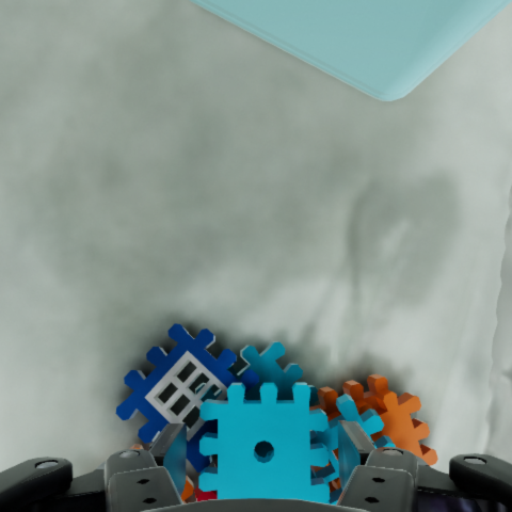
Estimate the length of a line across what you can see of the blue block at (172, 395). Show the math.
Physical size ≈ 4.0 cm
Opposite edges: (138, 430), (213, 356)
Size in the image = √((213 - 138)² + (430 - 356)²) = 105 px
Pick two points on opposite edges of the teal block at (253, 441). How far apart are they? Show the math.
Physical size ≈ 4.7 cm
Opposite edges: (199, 441), (321, 443)
Size in the image = √((321 - 199)² + (443 - 441)²) = 122 px
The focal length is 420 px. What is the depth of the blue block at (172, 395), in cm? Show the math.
Depth = focal length · physical size / size in the image = 420 · 4.0 / 105 = 16.0 cm
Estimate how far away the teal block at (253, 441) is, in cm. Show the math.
Depth = focal length · physical size / size in the image = 420 · 4.7 / 122 = 16.2 cm
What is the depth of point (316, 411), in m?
0.163
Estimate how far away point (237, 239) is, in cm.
19.8
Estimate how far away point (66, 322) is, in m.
0.176
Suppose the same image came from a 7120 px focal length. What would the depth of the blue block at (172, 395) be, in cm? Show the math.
Depth = focal length · physical size / size in the image = 7120 · 4.0 / 105 = 271.2 cm
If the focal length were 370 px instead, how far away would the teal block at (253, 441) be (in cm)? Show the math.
Depth = focal length · physical size / size in the image = 370 · 4.7 / 122 = 14.3 cm
